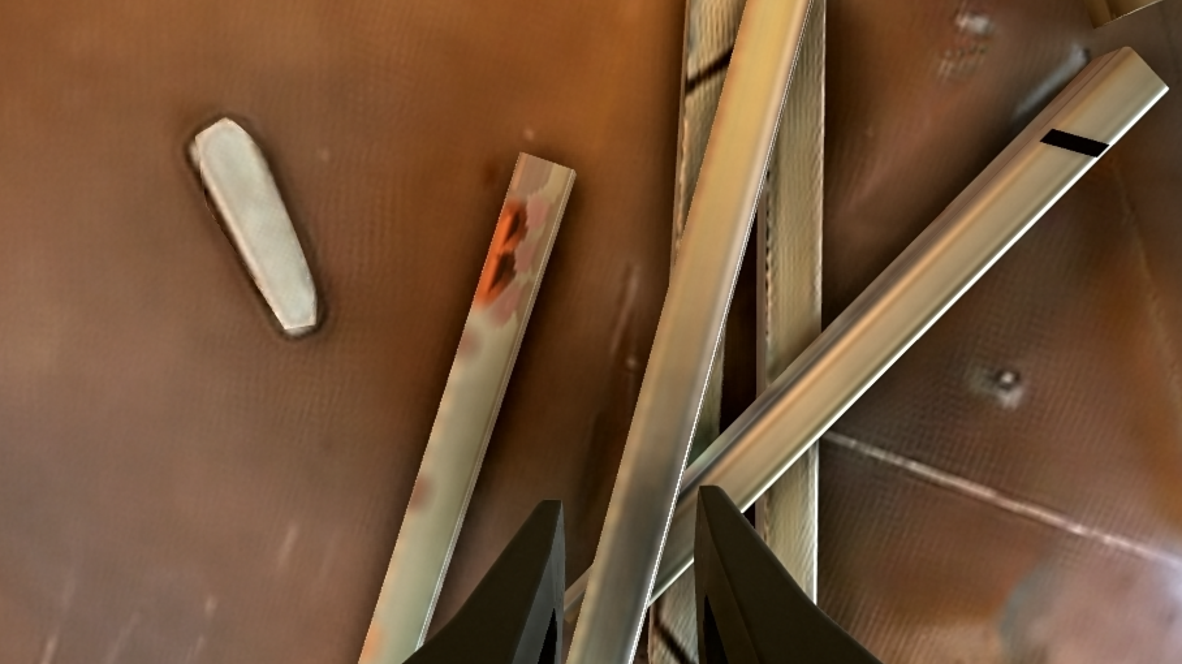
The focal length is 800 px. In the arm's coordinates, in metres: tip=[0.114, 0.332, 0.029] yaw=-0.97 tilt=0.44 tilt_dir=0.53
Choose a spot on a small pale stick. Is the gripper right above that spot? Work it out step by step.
Small pale stick: at (236, 210)
Where the gripper would land: (623, 459)
Gap right in the picture ≈ -0.085 m
Gap up in the picture ≈ 0.049 m
Picture right, in the arm's axes = (cos(yaw), sin(yaw)) = (cos(-0.97), sin(-0.97)) = (0.565, -0.825)
Picture up, in the arm's axes = (-sin(yaw), cos(yaw)) = (0.825, 0.565)
Move = gap right × picture right + gap up × picture up = -0.085 × (0.565, -0.825) + 0.049 × (0.825, 0.565) = (-0.008, 0.098) m
Goal = tip + move = (0.114, 0.332) + (-0.008, 0.098) = (0.106, 0.430) m
Length of the move = √((-0.008)² + 0.098²) = 0.098 m
Lined up (within 0.02 m)? 0.098 ≥ 0.02, so no
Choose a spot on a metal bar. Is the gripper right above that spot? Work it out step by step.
Metal bar: at (487, 322)
Where the gripper would land: (623, 459)
Gap right in the picture ≈ -0.029 m
Gap up in the picture ≈ 0.026 m
Picture right, in the arm's axes = (cos(yaw), sin(yaw)) = (cos(-0.97), sin(-0.97)) = (0.565, -0.825)
Picture up, in the arm's axes = (-sin(yaw), cos(yaw)) = (0.825, 0.565)
Move = gap right × picture right + gap up × picture up = -0.029 × (0.565, -0.825) + 0.026 × (0.825, 0.565) = (0.005, 0.039) m
Goal = tip + move = (0.114, 0.332) + (0.005, 0.039) = (0.119, 0.371) m
Length of the move = √(0.005² + 0.039²) = 0.039 m
Lined up (within 0.02 m)? 0.039 ≥ 0.02, so no
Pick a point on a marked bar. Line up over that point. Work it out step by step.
Marked bar: at (918, 292)
Where the gripper would land: (623, 459)
Gap right in the picture ≈ 0.058 m
Gap up in the picture ≈ 0.032 m
Picture right, in the arm's axes = (cos(yaw), sin(yaw)) = (cos(-0.97), sin(-0.97)) = (0.565, -0.825)
Picture up, in the arm's axes = (-sin(yaw), cos(yaw)) = (0.825, 0.565)
Move = gap right × picture right + gap up × picture up = 0.058 × (0.565, -0.825) + 0.032 × (0.825, 0.565) = (0.059, -0.030) m
Goal = tip + move = (0.114, 0.332) + (0.059, -0.030) = (0.173, 0.302) m
Length of the move = √(0.059² + (-0.030)²) = 0.066 m
Lined up before the move (within 0.02 m)? 0.066 ≥ 0.02, so no
